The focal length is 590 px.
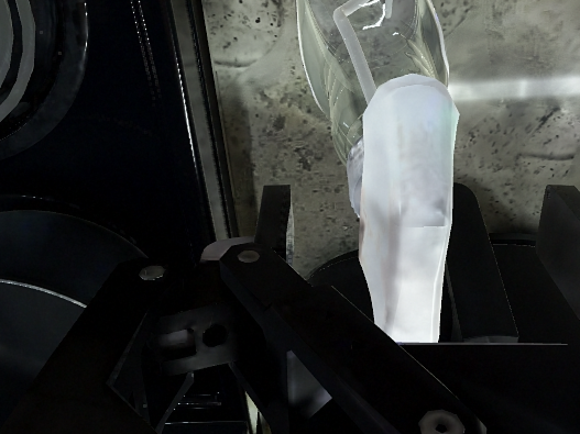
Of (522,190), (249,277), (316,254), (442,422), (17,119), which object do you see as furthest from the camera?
(316,254)

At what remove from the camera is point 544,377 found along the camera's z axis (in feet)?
0.296

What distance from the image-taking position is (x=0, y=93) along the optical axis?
397 millimetres

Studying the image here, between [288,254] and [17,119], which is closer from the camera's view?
[288,254]

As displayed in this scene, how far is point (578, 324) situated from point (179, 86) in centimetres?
31.5

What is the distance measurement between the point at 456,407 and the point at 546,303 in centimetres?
38.8

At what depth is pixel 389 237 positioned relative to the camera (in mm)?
150

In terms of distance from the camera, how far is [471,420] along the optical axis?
73 mm

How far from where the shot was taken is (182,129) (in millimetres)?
368

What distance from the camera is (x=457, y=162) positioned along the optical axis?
45.2cm

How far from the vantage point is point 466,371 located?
0.092 meters

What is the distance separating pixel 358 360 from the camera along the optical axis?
84 mm

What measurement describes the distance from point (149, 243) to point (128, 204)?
0.119 ft

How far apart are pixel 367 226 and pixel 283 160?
11.23 inches

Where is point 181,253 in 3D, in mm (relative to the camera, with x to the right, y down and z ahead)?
(-81, 27, 446)

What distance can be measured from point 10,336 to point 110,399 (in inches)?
17.91

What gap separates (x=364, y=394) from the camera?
0.257 ft

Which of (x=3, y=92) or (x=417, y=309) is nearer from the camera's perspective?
(x=417, y=309)

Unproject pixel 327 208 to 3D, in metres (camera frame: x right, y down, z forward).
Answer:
(0.030, -0.007, 0.482)

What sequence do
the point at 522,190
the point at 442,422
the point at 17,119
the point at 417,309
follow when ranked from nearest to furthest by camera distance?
the point at 442,422
the point at 417,309
the point at 17,119
the point at 522,190

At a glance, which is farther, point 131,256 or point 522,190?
point 522,190

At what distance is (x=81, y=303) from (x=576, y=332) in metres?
0.324

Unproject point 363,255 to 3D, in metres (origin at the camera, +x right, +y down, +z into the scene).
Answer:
(0.022, 0.012, 0.179)
